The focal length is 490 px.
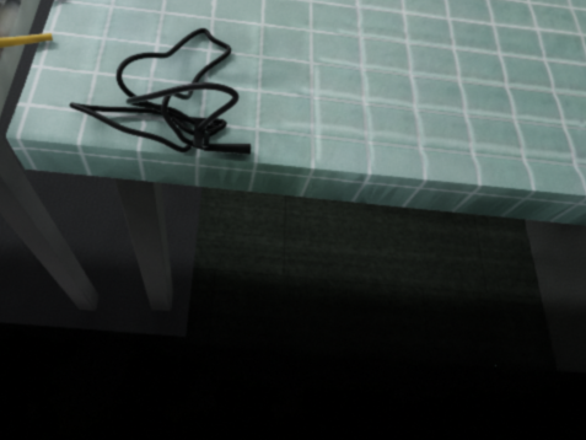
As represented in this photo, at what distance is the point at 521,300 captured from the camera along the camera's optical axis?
4.093 feet

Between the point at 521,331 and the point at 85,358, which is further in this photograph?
the point at 521,331

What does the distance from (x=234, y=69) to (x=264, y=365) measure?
0.775 meters

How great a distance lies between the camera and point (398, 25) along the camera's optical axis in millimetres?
490

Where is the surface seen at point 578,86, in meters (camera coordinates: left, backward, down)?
(-0.274, -0.497, -0.130)

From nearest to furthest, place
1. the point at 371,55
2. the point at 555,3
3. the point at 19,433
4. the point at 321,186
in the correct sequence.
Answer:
the point at 321,186, the point at 371,55, the point at 555,3, the point at 19,433

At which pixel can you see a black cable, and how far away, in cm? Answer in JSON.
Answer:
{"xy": [176, 114], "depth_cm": 39.0}

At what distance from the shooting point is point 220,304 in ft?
3.596

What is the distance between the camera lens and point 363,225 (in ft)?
4.102

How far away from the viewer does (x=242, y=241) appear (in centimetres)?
116.9

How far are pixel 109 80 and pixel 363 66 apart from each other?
0.230 m

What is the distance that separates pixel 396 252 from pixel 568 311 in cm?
43.4

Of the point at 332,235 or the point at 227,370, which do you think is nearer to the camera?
the point at 227,370

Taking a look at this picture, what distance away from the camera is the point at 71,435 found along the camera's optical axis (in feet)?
3.052

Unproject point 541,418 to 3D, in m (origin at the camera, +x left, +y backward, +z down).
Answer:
(-0.539, -1.135, 0.434)

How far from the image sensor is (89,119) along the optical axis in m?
0.379

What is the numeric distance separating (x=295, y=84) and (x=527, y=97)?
222mm

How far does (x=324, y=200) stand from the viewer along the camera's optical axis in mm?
1259
